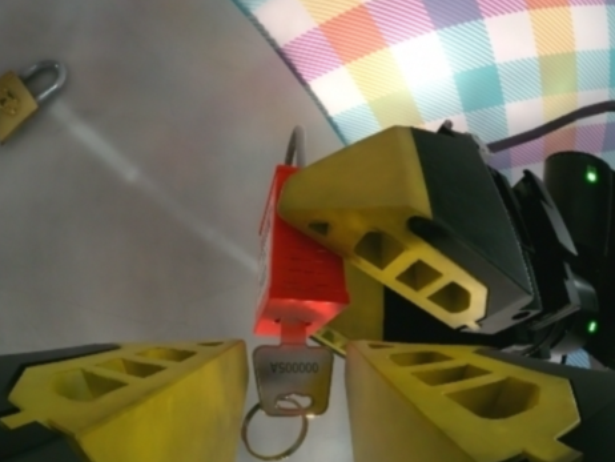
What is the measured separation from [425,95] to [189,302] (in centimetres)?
49.9

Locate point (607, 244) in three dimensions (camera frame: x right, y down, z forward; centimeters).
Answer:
(17.8, 0.6, 8.9)

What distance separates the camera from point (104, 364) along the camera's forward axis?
0.032 m

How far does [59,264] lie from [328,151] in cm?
43.4

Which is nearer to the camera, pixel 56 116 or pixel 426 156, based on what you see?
pixel 426 156

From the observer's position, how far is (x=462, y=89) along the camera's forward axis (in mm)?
394

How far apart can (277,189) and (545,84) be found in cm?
56.4

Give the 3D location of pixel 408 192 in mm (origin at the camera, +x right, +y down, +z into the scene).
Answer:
(20, -8, 52)

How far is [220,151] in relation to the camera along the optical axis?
275mm

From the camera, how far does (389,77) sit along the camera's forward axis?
1.383ft

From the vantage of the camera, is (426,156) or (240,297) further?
(240,297)

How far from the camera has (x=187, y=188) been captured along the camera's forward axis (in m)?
0.237

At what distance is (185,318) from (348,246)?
0.203 m

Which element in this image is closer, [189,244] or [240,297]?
[189,244]

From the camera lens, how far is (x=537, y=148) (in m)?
0.424

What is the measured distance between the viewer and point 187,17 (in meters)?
0.243

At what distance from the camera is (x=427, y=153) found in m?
0.064
